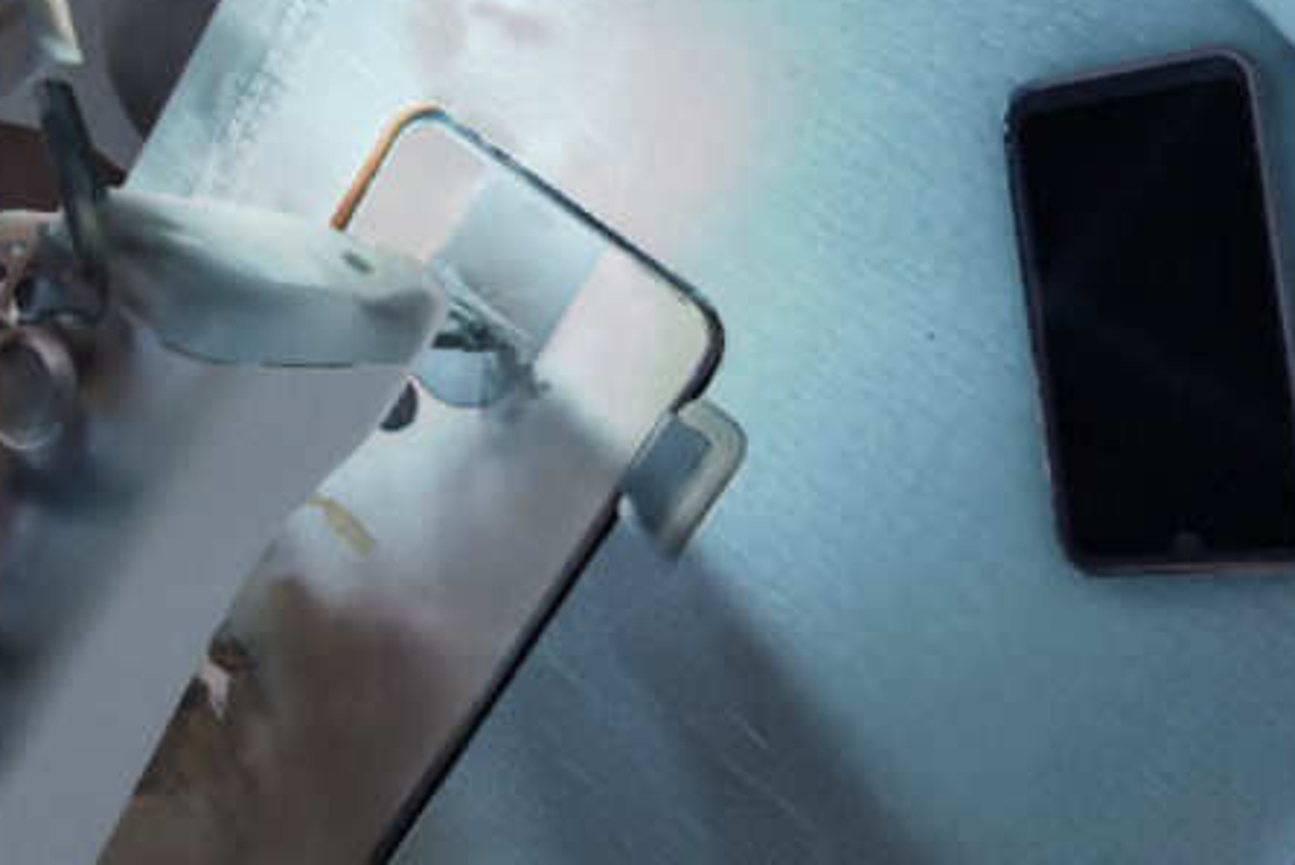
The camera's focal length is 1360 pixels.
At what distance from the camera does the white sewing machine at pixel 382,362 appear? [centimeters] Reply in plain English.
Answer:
The camera depth at the white sewing machine at pixel 382,362 is 42.5 cm.
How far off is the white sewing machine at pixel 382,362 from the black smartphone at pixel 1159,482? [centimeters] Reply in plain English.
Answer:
The distance of the black smartphone at pixel 1159,482 from the white sewing machine at pixel 382,362 is about 25.7 cm.
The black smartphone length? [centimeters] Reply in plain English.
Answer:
In real life, the black smartphone is about 16.9 cm long.
